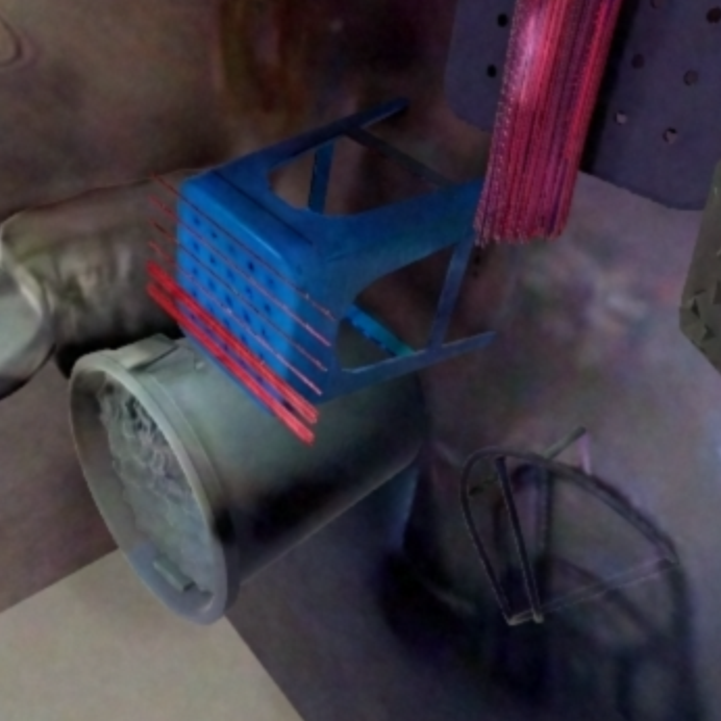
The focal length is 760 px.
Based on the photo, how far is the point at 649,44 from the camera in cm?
55.5

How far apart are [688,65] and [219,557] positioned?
94.3 cm

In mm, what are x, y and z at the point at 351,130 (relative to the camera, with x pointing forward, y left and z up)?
(1191, 19, 365)

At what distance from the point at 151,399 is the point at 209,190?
1.166ft

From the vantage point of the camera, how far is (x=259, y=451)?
49.47 inches

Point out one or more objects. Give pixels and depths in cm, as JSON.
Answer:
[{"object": "blue plastic stool", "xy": [426, 221], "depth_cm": 103.4}]

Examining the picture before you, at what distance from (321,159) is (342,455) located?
523 millimetres

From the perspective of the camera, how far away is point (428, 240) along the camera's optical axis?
1.043 m

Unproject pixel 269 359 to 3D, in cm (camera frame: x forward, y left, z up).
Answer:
(103.8, 12.8, 0.3)

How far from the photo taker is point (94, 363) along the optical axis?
1.284 meters

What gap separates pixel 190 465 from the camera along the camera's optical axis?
3.783 feet

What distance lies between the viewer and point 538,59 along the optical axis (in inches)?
22.62

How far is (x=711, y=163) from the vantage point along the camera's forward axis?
554 millimetres

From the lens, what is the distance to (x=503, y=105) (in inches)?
24.40

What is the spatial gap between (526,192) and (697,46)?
6.25 inches
